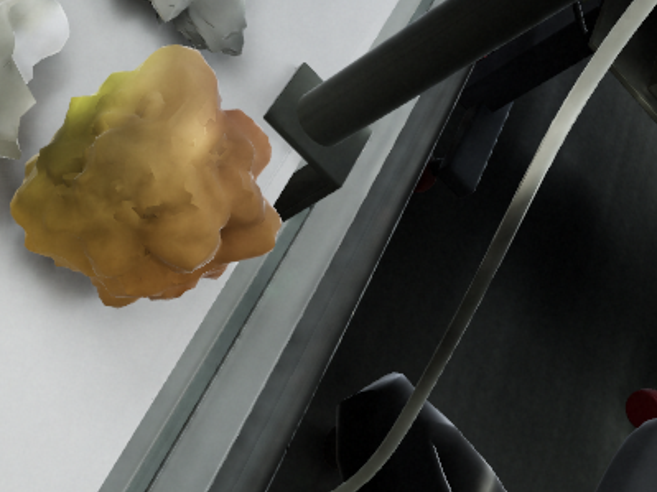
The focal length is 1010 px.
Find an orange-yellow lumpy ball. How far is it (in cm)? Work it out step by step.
Location: (149, 185)
Edge pixels: (28, 249), (259, 125)
Span in the image = sqrt((259 - 28)^2 + (249 - 125)^2) = 262 px
Actual span ≈ 7.9 cm
Depth = focal length * actual span / span in the image = 1010 * 7.9 / 262 = 30.5 cm
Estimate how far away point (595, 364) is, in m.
1.77
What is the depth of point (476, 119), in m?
1.60
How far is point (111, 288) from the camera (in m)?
0.30
